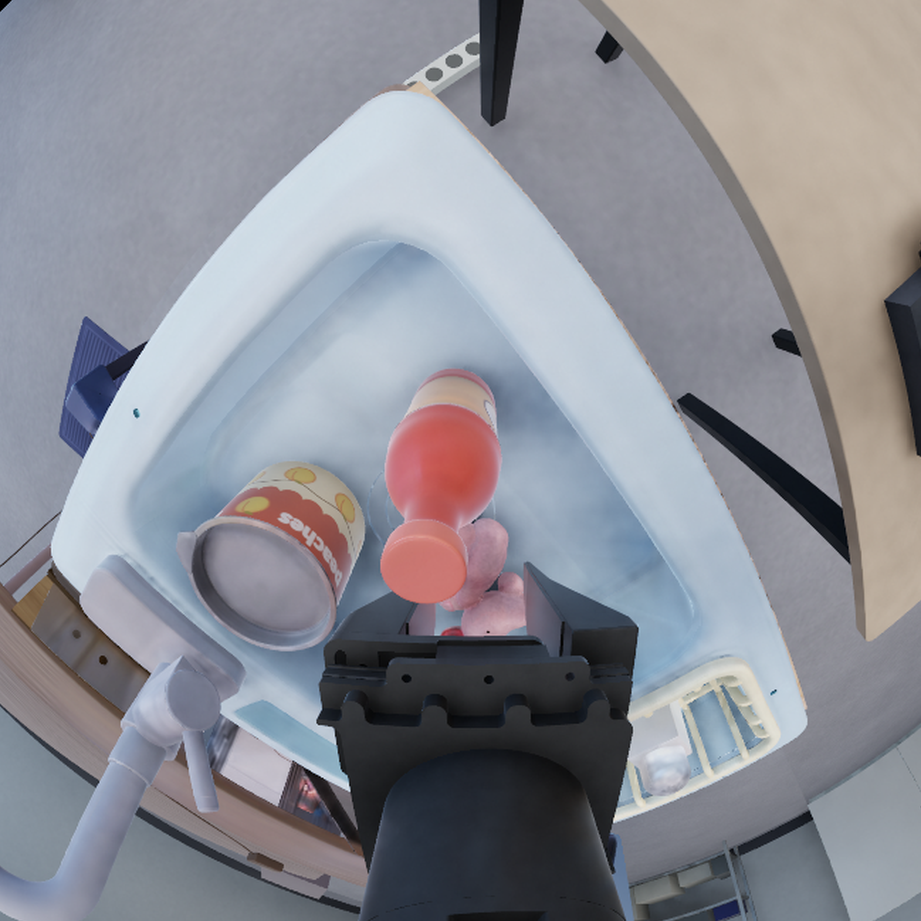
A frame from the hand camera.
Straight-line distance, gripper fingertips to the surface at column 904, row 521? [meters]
Approx. 0.388 m
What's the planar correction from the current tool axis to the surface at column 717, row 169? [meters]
Right: 0.137 m / up: 0.219 m
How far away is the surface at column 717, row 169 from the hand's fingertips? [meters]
Approx. 0.258 m
